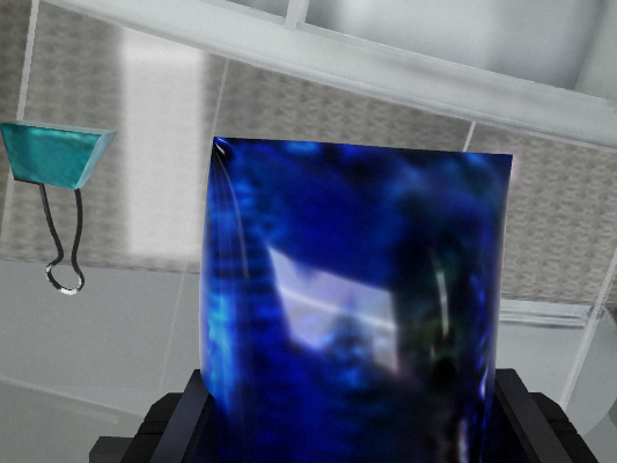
| farther object (the blue snack package at (333, 256) | the teal binder clip at (60, 144)) | The teal binder clip. |
| depth reading for point (575, 434) | 11.4 centimetres. |
| point (108, 9) range from camera | 10.9 centimetres. |
| Euclidean distance the blue snack package at (333, 256) to point (258, 361) | 2.3 centimetres. |
| distance camera to point (475, 48) | 12.7 centimetres. |
| Distance (point (575, 434), the teal binder clip at (60, 144)) | 15.1 centimetres. |
| point (355, 219)–point (108, 9) distance | 5.5 centimetres. |
